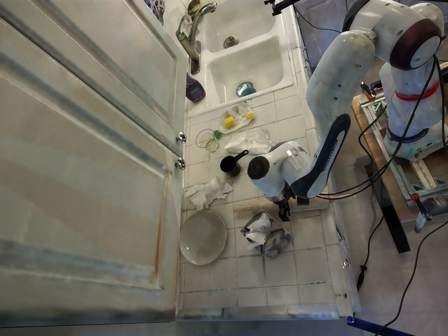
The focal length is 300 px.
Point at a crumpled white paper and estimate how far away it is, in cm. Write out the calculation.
Pixel: (204, 199)
Edge pixels: (191, 201), (227, 183)
Size in the image = sqrt((227 - 191)^2 + (201 - 183)^2) = 40 px
Physical size ≈ 17.4 cm
Distance = focal length * physical size / size in the image = 300 * 17.4 / 40 = 130.5 cm
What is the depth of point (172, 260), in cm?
67.1
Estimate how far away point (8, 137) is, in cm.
39.7
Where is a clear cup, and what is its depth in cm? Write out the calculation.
Pixel: (204, 142)
Edge pixels: (201, 130), (212, 154)
Size in the image = sqrt((212 - 201)^2 + (154 - 130)^2) = 26 px
Physical size ≈ 12.1 cm
Distance = focal length * physical size / size in the image = 300 * 12.1 / 26 = 139.6 cm
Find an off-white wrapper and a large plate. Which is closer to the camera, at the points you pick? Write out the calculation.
Off-white wrapper: pixel (238, 111), depth ≈ 142.2 cm
Large plate: pixel (210, 230), depth ≈ 123.4 cm
Compare the depths: 123.4 < 142.2
Closer: large plate
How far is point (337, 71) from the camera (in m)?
0.66
